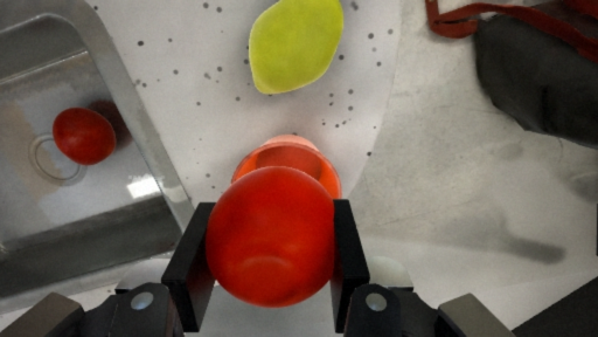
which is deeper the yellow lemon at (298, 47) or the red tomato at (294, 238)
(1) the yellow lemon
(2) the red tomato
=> 1
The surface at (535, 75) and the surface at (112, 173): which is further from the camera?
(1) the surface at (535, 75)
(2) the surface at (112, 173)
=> 1
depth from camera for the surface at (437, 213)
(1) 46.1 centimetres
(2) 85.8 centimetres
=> 2
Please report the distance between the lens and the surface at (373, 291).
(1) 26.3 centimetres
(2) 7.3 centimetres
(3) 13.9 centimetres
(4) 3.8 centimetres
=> 2
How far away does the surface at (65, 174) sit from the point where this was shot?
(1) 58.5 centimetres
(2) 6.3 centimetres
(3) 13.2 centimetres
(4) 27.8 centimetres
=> 4
